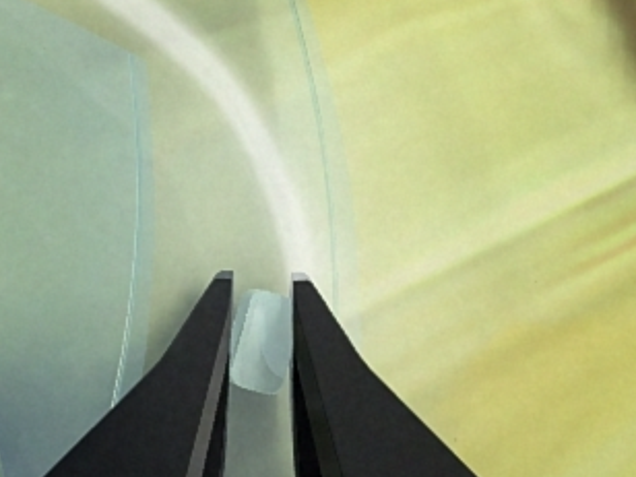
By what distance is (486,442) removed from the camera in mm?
151

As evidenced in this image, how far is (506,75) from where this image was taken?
0.162 m

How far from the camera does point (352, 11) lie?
149 mm

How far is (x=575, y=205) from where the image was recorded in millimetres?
165

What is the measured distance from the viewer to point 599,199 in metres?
0.167

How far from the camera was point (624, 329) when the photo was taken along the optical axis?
165 millimetres

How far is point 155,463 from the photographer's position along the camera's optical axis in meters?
0.060

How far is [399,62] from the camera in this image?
0.500ft

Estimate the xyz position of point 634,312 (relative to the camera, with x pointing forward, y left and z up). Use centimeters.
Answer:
(16.7, -8.5, -1.5)

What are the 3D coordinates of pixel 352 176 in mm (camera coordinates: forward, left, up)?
(146, -8, 19)

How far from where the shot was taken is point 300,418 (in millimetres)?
102

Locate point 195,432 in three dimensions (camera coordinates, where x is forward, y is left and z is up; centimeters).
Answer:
(6.5, 1.4, -2.0)
